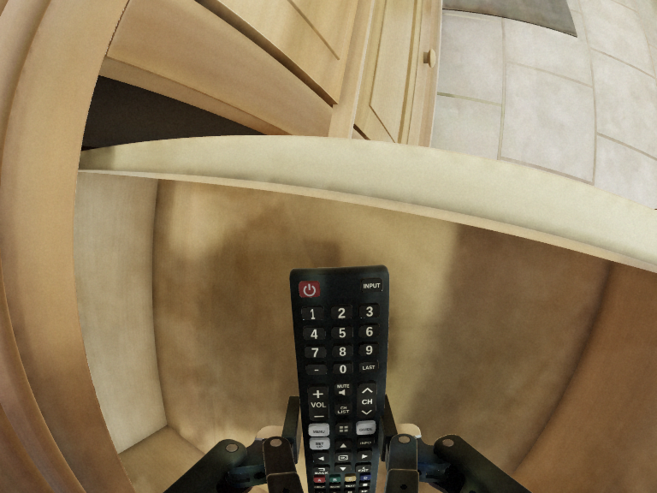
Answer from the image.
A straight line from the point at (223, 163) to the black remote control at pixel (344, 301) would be 0.076 meters long.
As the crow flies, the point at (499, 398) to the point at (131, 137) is 0.403 meters.
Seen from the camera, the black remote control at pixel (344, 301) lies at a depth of 0.116 meters.
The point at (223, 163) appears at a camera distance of 0.060 meters.
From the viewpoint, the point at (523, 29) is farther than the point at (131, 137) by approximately 0.303 meters.
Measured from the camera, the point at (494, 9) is 0.562 meters away.
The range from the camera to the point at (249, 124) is 0.141 meters.
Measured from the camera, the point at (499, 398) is 0.144 meters away.
